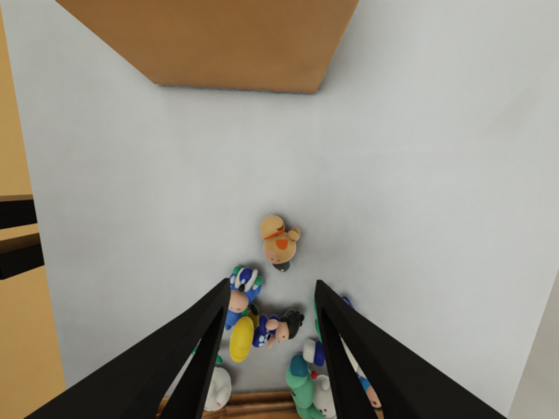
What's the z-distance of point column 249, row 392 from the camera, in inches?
Approximately 8.5 inches

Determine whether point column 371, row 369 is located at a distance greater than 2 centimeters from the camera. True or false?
True

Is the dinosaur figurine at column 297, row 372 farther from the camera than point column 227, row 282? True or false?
True

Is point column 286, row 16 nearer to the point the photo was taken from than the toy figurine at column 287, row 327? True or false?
True

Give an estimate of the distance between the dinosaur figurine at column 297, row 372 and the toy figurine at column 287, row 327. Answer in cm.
Approximately 6.5 centimeters

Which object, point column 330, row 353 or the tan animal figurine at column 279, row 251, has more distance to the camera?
The tan animal figurine at column 279, row 251

